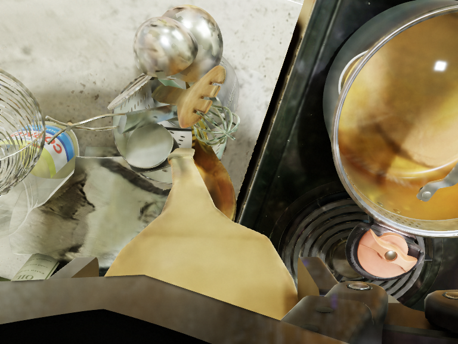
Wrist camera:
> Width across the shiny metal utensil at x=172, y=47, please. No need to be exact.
about 6 cm
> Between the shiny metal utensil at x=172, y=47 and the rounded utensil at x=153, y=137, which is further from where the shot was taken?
the rounded utensil
